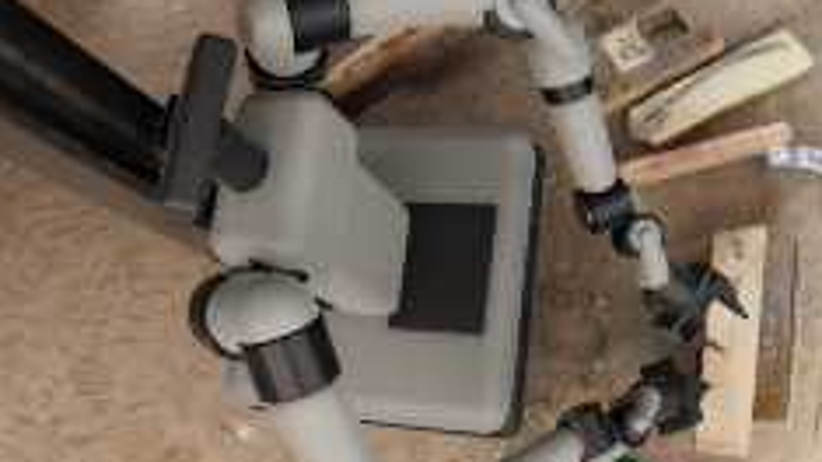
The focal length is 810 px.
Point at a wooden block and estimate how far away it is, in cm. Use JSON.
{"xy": [785, 323], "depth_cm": 117.9}
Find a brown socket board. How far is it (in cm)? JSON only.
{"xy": [669, 54], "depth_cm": 137.9}
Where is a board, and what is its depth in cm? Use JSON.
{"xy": [344, 96], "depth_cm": 147.1}
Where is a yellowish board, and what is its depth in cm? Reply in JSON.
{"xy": [708, 92], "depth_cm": 136.4}
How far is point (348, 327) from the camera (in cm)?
122.3
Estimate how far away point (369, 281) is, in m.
1.07
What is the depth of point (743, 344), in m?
1.16
